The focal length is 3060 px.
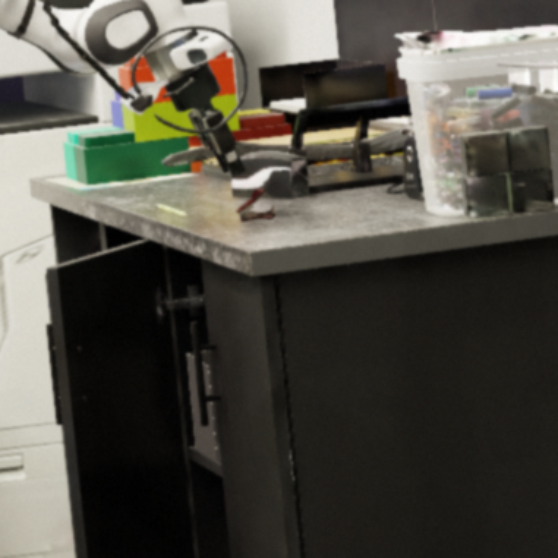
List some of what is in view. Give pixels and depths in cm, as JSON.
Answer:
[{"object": "clear plastic tub", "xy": [445, 88], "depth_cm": 437.4}, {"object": "open black cabinet door", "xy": [110, 484], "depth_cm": 470.1}]

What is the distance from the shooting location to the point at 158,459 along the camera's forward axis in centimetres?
482.7

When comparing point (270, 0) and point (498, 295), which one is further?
point (270, 0)

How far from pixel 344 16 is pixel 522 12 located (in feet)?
3.00

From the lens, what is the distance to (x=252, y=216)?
15.115 ft

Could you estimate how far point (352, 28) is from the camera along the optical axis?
5.69 m

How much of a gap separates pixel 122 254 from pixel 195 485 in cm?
41.3

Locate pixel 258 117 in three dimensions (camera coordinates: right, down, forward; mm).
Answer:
(-37, -287, 5448)

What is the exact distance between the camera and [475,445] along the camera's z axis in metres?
4.39

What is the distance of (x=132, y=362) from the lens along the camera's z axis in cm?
476.3

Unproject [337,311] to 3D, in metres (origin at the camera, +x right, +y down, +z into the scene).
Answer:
(0.082, 0.045, 4.306)

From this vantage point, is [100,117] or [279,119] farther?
[100,117]

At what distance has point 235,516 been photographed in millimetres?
4562

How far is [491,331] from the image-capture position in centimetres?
437.8

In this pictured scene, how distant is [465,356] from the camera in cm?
437.0

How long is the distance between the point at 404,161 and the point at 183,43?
1.340ft

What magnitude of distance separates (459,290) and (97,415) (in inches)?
25.51

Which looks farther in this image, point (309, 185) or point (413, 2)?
point (413, 2)
